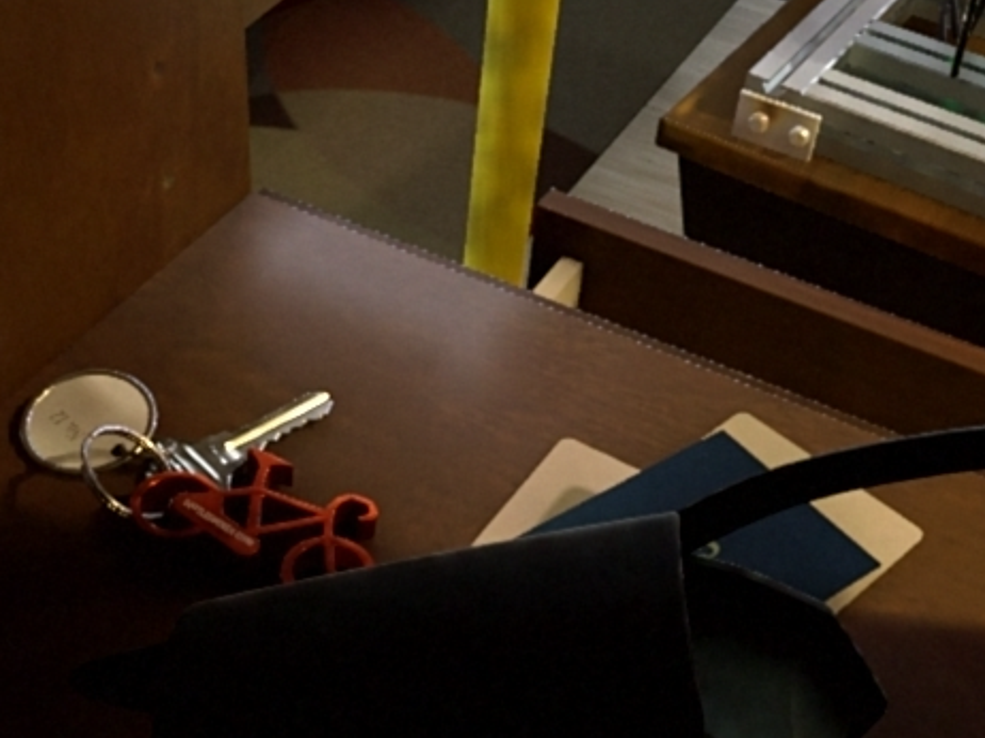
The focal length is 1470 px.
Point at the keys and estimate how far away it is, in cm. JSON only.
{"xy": [190, 476], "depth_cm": 32.4}
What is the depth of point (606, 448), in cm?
35.1
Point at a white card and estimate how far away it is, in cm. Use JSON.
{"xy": [900, 536], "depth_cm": 33.3}
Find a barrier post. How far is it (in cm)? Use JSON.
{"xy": [527, 41], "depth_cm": 130.9}
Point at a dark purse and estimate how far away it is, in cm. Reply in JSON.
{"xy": [559, 683], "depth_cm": 16.6}
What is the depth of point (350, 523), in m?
0.329
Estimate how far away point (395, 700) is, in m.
0.171
